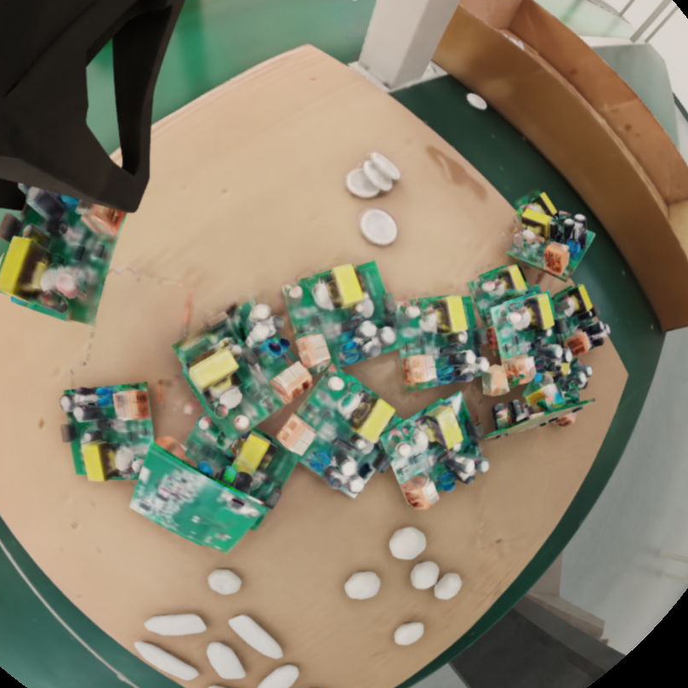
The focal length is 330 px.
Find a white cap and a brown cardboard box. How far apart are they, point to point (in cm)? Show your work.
White cap: at (383, 233), depth ≈ 16.6 cm
Brown cardboard box: at (552, 99), depth ≈ 16.3 cm
Difference in the image plane ≈ 18.5 cm
Depth difference = 16.6 - 16.3 = 0.3 cm
Total distance = sqrt(difference in the image plane^2 + depth difference^2) = sqrt(18.5^2 + 0.3^2) = 18.5 cm
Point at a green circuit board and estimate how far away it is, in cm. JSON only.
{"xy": [51, 242], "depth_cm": 8.5}
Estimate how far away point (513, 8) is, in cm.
24.0
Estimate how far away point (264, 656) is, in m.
0.104
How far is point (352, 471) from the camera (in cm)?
12.1
